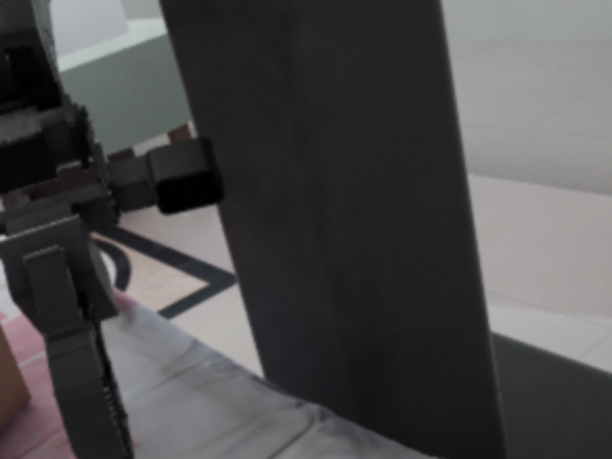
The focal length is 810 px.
Input: How far does the camera sit from the spot at pixel (514, 168)?
Output: ~221.5 centimetres
Input: How far apart, point to point, are the spot at pixel (22, 118) and the spot at pixel (514, 168)?
Output: ~181.8 centimetres
Input: What distance separates the spot at pixel (22, 118) from the camera?
Output: ~55.6 centimetres
Input: How far is the spot at pixel (302, 355) to the spot at pixel (340, 191)?
Output: ~16.9 centimetres
